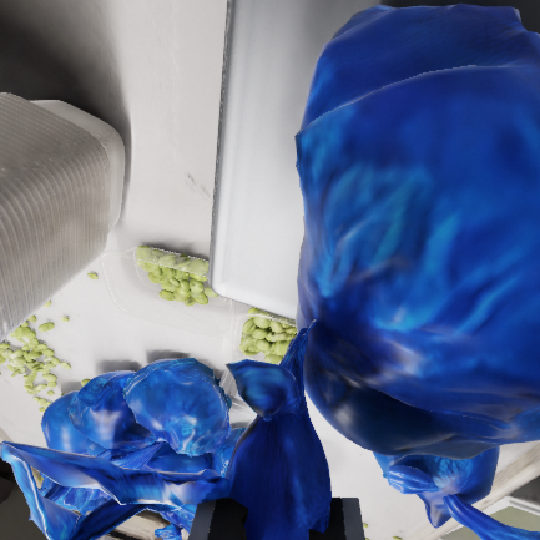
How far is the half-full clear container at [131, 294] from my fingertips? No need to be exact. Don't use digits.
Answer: Seventeen inches.
